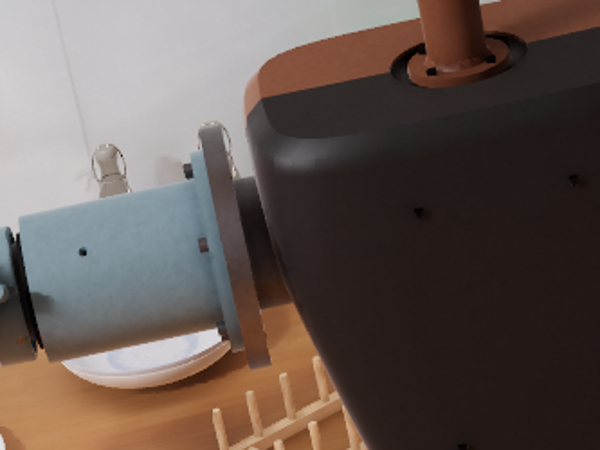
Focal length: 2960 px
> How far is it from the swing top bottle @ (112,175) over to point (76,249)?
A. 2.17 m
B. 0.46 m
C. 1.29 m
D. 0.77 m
C
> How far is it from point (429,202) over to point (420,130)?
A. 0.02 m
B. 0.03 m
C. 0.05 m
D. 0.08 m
C
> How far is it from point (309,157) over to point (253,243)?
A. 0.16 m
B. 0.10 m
B
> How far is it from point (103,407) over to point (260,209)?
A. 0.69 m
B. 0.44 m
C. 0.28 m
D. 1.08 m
D
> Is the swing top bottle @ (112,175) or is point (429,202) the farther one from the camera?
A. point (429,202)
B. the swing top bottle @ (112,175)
B
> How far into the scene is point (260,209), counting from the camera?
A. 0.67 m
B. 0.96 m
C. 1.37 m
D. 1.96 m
D
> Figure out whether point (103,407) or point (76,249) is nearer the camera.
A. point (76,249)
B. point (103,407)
A
